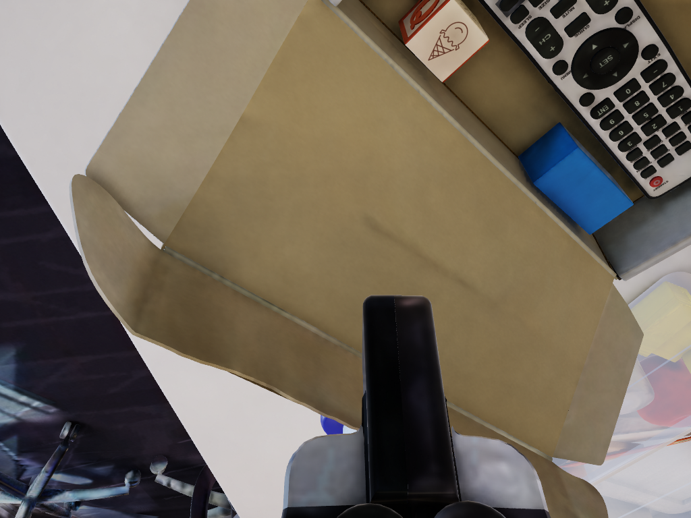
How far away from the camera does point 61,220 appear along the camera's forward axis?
0.343 meters

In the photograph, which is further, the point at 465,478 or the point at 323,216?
the point at 323,216

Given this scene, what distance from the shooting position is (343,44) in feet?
0.724

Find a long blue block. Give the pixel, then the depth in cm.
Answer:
[586, 182], 29.4 cm

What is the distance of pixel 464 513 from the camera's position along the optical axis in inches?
2.58

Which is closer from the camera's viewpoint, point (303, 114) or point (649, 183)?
point (303, 114)

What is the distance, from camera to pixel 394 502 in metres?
0.071

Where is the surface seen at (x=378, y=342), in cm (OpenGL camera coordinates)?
(0.6, -1.4, -8.8)

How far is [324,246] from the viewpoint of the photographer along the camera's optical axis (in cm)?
22.1

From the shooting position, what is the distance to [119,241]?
0.166m

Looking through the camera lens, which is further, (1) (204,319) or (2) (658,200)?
(2) (658,200)

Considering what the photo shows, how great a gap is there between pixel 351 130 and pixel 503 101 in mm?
111

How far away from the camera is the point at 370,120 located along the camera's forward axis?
0.229 meters

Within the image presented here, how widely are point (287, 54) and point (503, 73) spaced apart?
12.9 cm

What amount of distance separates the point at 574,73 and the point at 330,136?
5.09 inches

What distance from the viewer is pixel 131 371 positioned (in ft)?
5.629

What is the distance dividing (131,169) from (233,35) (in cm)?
6.2

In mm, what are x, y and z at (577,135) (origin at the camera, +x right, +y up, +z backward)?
(134, 71, -307)
